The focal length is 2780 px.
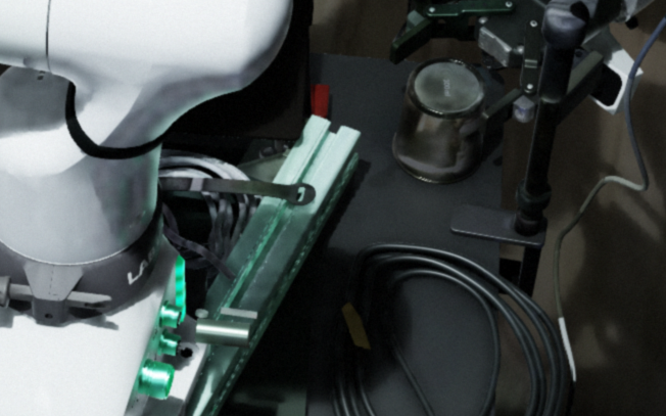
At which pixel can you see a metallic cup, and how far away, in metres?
(450, 146), 2.014 metres

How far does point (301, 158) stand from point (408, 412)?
0.204 m

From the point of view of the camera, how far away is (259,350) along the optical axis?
1919mm

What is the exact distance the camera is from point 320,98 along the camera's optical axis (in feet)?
6.773

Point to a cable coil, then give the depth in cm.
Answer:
(540, 387), 192.0 cm

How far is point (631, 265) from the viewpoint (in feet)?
9.221

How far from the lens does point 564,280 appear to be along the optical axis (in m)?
2.842

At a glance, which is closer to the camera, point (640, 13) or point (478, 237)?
point (478, 237)

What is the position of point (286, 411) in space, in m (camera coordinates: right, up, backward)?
(-0.032, -0.138, -1.887)

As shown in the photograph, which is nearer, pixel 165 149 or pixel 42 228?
pixel 42 228

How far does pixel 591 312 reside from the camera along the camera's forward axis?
9.438ft

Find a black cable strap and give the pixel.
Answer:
(244, 189)

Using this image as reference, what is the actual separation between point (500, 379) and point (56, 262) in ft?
4.392

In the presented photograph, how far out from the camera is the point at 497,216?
2.018 meters

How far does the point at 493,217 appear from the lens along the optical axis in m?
2.017

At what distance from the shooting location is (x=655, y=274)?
281.8cm

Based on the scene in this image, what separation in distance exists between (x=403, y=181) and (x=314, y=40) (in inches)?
23.09

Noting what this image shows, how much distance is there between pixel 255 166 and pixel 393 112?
13.2 cm

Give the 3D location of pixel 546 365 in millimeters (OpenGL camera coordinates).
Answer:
(228, -168, -2956)

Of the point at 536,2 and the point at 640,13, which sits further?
the point at 640,13
